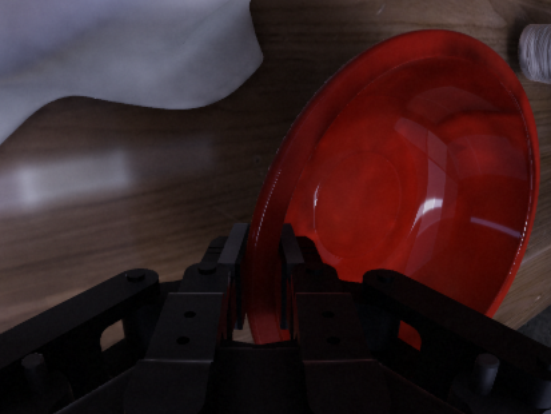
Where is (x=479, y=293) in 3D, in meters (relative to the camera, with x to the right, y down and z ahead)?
(0.110, 0.046, 0.211)

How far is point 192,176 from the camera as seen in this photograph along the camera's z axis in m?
0.230

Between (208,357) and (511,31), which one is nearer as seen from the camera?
(208,357)

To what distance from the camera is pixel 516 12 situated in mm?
325

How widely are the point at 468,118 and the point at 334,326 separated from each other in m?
0.156

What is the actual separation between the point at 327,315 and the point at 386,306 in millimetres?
24

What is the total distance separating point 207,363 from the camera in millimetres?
64

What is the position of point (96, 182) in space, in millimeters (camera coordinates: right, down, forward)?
(-90, -13, 205)

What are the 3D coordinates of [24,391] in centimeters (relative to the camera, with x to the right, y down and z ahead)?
(-5.1, 3.7, 7.2)

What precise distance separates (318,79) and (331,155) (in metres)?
0.079

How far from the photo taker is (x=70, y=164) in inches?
7.71

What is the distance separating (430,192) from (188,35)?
0.148 m

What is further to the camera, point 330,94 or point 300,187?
point 300,187

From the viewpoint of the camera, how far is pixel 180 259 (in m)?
0.240

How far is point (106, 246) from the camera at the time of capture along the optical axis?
0.709 ft

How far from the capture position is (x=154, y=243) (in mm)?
229

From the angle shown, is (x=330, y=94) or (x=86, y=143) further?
(x=86, y=143)

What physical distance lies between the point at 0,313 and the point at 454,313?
21.8 centimetres

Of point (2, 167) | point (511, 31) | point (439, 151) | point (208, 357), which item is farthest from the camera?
point (511, 31)

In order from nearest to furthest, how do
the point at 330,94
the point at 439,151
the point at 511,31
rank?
the point at 330,94, the point at 439,151, the point at 511,31

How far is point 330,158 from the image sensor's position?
0.625ft

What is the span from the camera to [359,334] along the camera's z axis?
76mm
